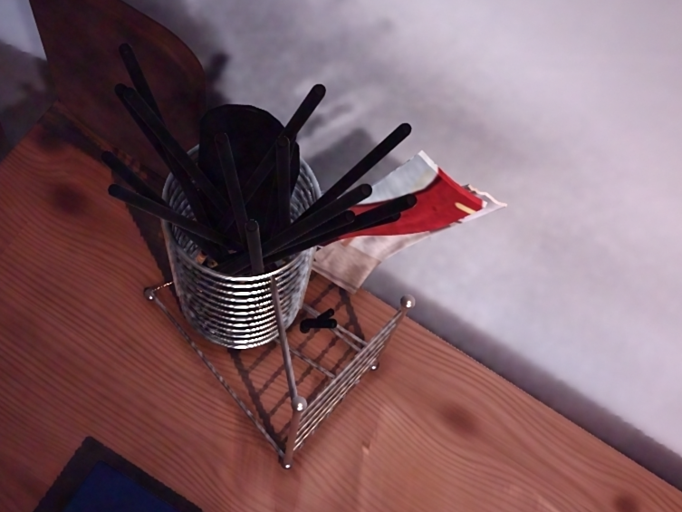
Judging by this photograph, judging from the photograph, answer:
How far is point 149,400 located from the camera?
0.700 m

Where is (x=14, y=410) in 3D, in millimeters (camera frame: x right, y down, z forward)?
(-206, 98, 690)

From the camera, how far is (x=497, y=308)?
0.698 meters

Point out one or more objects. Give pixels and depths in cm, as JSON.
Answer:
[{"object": "black chopstick", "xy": [220, 238], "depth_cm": 61.9}]

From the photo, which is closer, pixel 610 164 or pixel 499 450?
pixel 610 164

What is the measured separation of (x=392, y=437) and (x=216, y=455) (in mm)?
112

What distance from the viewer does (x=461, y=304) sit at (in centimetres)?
72.6

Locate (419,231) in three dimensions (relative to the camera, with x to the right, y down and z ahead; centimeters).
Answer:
(4.1, -1.3, 57.2)

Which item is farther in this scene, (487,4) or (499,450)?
(499,450)

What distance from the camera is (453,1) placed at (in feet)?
1.517

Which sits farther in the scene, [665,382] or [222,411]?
[222,411]

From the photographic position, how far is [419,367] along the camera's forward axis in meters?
0.725

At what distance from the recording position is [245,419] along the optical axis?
2.303 ft

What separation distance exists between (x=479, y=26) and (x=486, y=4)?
16 mm

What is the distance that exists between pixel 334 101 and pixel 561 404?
301mm

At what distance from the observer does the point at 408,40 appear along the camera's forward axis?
50.5 centimetres

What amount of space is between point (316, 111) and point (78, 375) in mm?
237

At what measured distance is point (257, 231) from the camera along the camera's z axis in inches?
19.69
